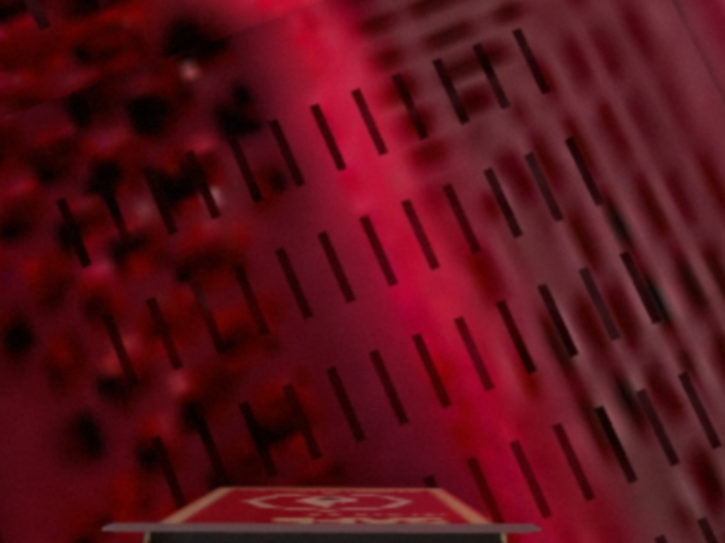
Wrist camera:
Prompt: Estimate the camera's range to pixel x=321, y=167. Measure in cm.
Response: 25.4 cm

Prompt: Camera-to-pixel x=120, y=467 range, in cm?
Response: 23.3 cm

Prompt: Find the distance between pixel x=243, y=393 and the camera. Measure in cm.
Response: 23.9 cm

Prompt: depth of pixel x=217, y=45
Measure in cm.
Response: 26.1 cm

Prompt: Pixel x=643, y=40 — depth, in cm?
Response: 26.6 cm

